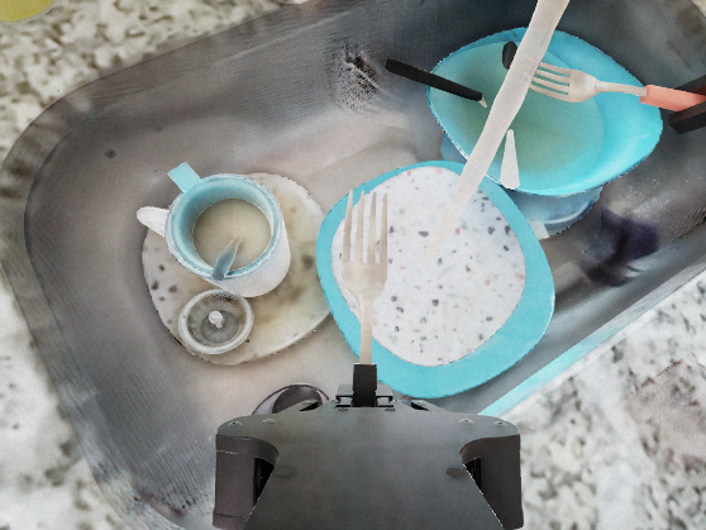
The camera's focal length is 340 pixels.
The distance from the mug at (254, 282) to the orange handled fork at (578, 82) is 275 mm.
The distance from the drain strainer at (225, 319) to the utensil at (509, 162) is 309 mm.
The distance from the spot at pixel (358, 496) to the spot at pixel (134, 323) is 290 mm.
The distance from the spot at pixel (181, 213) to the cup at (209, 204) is 29 mm.
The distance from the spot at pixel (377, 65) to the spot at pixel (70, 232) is 314 mm.
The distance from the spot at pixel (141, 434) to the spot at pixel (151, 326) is 110 mm.
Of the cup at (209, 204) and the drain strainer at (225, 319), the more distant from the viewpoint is the drain strainer.
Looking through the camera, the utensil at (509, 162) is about 317 mm away.
